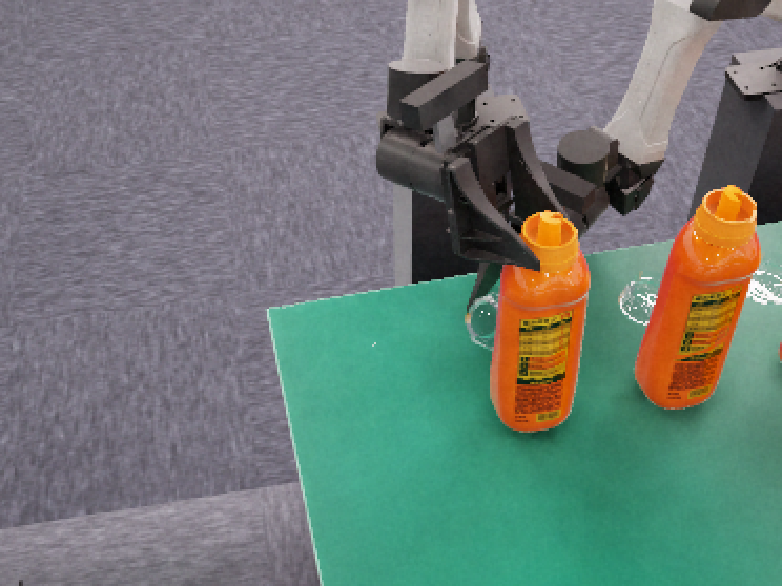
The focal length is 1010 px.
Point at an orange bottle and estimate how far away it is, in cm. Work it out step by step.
Pixel: (705, 339)
Opposite edges: (660, 283), (741, 312)
Apparent size = √((741 − 660)² + (312 − 283)²) = 86 px
Actual size ≈ 8.9 cm
Depth = focal length × actual size / apparent size = 1010 × 8.9 / 86 = 104.5 cm
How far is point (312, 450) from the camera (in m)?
1.091
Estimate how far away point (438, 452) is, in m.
1.084
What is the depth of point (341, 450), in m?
1.090
